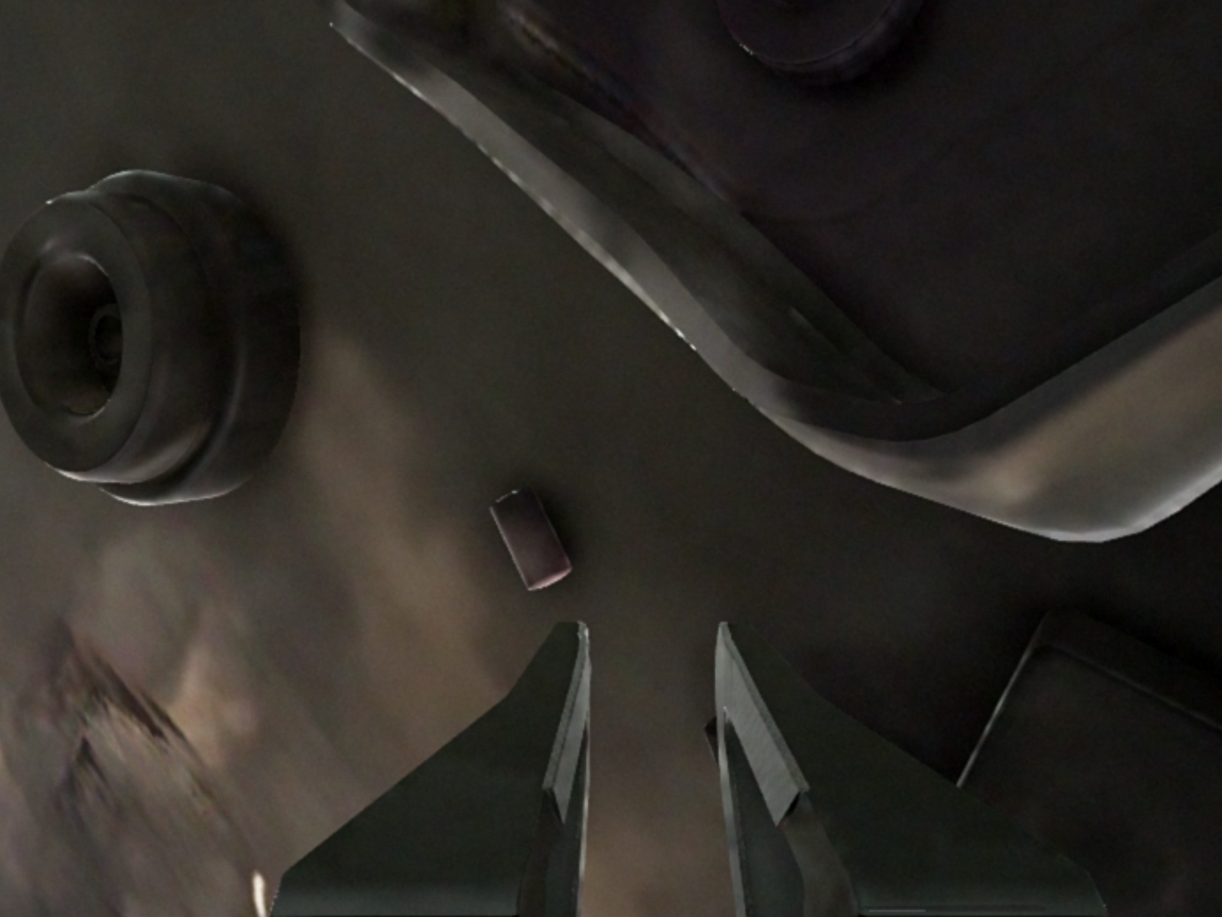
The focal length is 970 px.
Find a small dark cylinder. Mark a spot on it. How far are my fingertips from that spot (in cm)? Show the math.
Where the fingertips would meet: at (652, 656), depth ~ 15.9 cm
Small dark cylinder: at (532, 525), depth ~ 27.1 cm
Forward = object depth - fingertip depth = 27.1 - 15.9 = 11.2 cm
Right of the fingertips ~ -2.9 cm
Down from the fingertips ~ -1.2 cm
Distance = sqrt(forward**2 + right**2 + down**2) = sqrt(11.2**2 + (-2.9)**2 + (-1.2)**2) = 11.6 cm
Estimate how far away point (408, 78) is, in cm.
19.2
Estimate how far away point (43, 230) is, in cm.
31.1
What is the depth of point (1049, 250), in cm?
20.8
